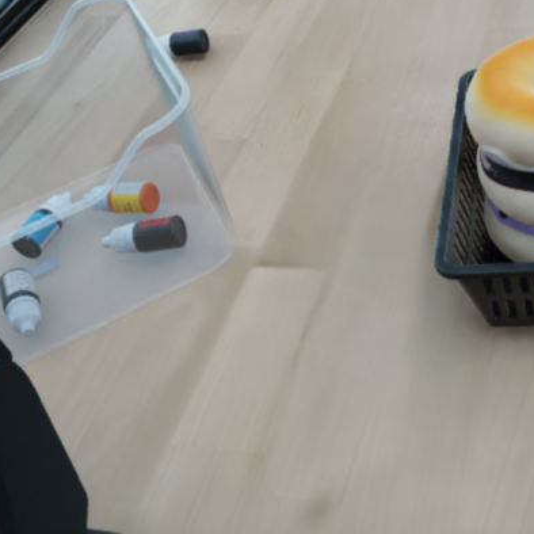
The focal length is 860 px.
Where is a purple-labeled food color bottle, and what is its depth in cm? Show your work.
Location: (178, 41)
Edges: (171, 45), (208, 40)
Size in the image = √((208 - 171)² + (45 - 40)²) = 37 px
Physical size ≈ 2.8 cm
Depth = focal length × physical size / size in the image = 860 × 2.8 / 37 = 65.1 cm
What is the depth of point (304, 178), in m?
0.52
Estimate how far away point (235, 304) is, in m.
0.45
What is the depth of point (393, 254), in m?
0.46
